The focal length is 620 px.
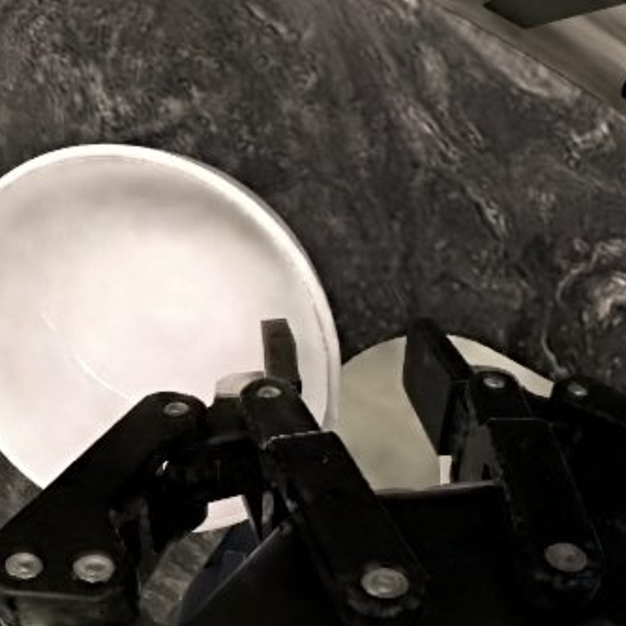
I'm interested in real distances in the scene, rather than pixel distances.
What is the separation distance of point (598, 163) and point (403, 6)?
0.252 ft

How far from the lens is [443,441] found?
143 mm

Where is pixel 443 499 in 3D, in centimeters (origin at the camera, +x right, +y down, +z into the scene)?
(2.2, 3.0, 9.7)

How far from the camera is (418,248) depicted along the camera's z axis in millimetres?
193

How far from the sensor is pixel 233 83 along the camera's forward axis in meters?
0.179

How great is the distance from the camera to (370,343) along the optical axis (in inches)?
8.14

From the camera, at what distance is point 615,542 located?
0.086m

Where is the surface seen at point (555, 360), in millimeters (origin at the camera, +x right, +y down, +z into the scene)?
(83, 17, 202)

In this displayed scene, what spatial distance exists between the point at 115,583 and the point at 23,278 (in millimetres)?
139

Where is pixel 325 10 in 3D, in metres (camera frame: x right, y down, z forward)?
(0.005, -0.089, 0.168)

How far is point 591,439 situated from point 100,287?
0.157 metres

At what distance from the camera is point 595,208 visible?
0.182 m

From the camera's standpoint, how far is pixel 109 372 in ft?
0.687

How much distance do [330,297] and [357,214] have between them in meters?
0.029

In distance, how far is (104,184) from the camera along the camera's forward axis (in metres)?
0.175

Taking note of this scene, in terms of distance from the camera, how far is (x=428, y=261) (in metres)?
0.194
